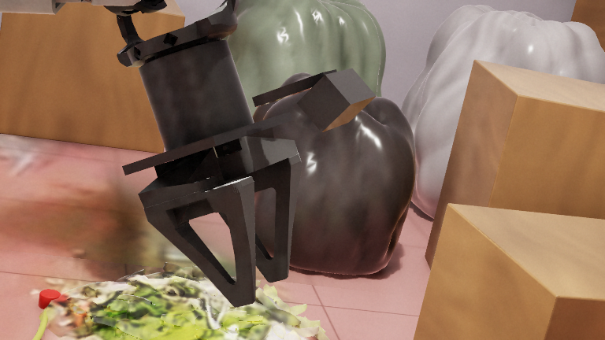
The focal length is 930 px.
**Tell me the distance between the camera and the red cap @ (47, 293).
a) 3.12 m
b) 1.72 m
c) 5.65 m
d) 10.23 m**
b

**Work out how far the surface at (479, 160) is from the camera's viewpoint.
a) 1.22 m
b) 3.40 m
c) 2.04 m
d) 0.73 m**
c

**Tell me the distance between the camera and the surface at (62, 227).
a) 2.10 m
b) 0.47 m
c) 0.78 m
d) 1.28 m**
a

**How far from the camera would you say the surface at (433, 243) is?
a) 0.85 m
b) 1.40 m
c) 2.31 m**
c

**Which is more close to camera, the surface at (309, 324) or the surface at (298, 260)?
a) the surface at (298, 260)
b) the surface at (309, 324)**
b

**Verify: the surface at (466, 296) has smaller depth from the camera than the surface at (272, 291).
a) No
b) Yes**
b

**Tell me how far it is between the surface at (298, 260) and the surface at (433, 243).
a) 0.82 m
b) 0.40 m
c) 1.71 m**
b

**The surface at (479, 160) and the red cap @ (47, 293): distance?
a) 3.04 m
b) 1.70 m
c) 5.46 m
d) 0.94 m**
d

